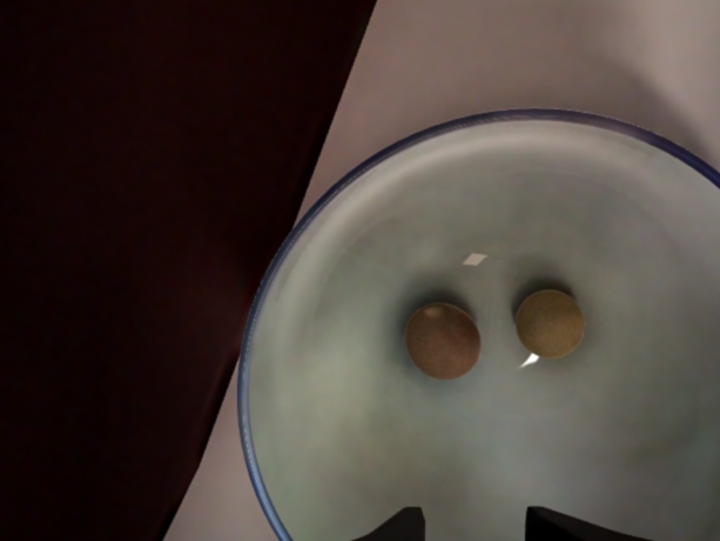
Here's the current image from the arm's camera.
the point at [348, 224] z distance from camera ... 10.3 in
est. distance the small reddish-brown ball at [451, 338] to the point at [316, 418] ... 1.7 in
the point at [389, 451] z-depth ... 11.6 in
